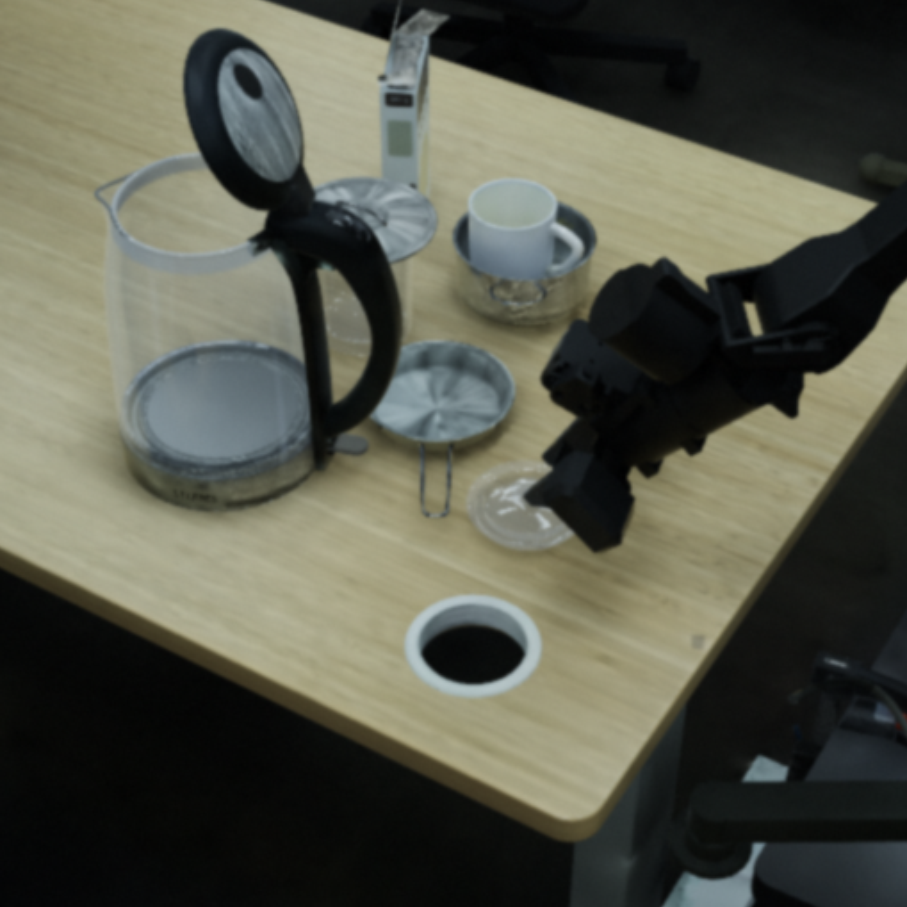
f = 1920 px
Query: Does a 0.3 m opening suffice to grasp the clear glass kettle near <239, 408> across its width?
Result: Yes.
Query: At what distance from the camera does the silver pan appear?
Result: About 1.53 m.
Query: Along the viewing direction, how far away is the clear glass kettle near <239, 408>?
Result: About 1.37 m.
